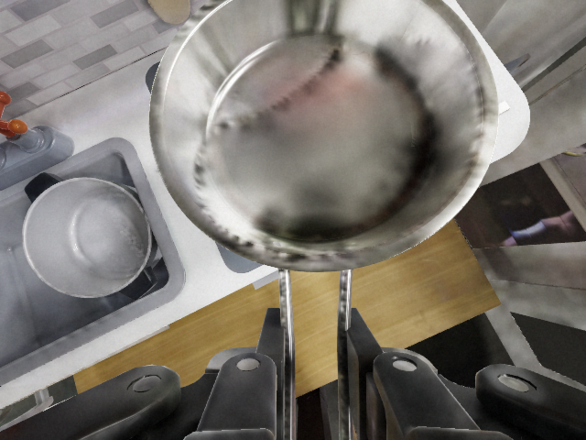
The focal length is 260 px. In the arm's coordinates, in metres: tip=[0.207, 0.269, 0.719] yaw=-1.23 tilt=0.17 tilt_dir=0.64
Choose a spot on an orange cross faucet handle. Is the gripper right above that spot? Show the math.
Orange cross faucet handle: at (8, 131)
Going straight down, the gripper lands at: (307, 271)
Offset right in the image ≈ -0.270 m
Offset up in the image ≈ 0.145 m
Image right, in the arm's axes = (cos(yaw), sin(yaw)) = (cos(-1.23), sin(-1.23)) = (0.334, -0.942)
Image up, in the arm's axes = (-sin(yaw), cos(yaw)) = (0.942, 0.334)
Move = offset right × image right + offset up × image up = -0.270 × (0.334, -0.942) + 0.145 × (0.942, 0.334) = (0.046, 0.303) m
Target = tip + move = (0.207, 0.269) + (0.046, 0.303) = (0.253, 0.572) m
Length of the move = √(0.046² + 0.303²) = 0.306 m
Lined up (within 0.02 m)? 0.306 ≥ 0.02, so no
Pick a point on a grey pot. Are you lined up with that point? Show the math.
Grey pot: at (95, 233)
Going straight down, the gripper lands at: (307, 271)
Offset right in the image ≈ -0.262 m
Offset up in the image ≈ 0.063 m
Image right, in the arm's axes = (cos(yaw), sin(yaw)) = (cos(-1.23), sin(-1.23)) = (0.334, -0.942)
Image up, in the arm's axes = (-sin(yaw), cos(yaw)) = (0.942, 0.334)
Move = offset right × image right + offset up × image up = -0.262 × (0.334, -0.942) + 0.063 × (0.942, 0.334) = (-0.028, 0.268) m
Target = tip + move = (0.207, 0.269) + (-0.028, 0.268) = (0.179, 0.537) m
Length of the move = √((-0.028)² + 0.268²) = 0.269 m
Lined up (within 0.02 m)? 0.269 ≥ 0.02, so no
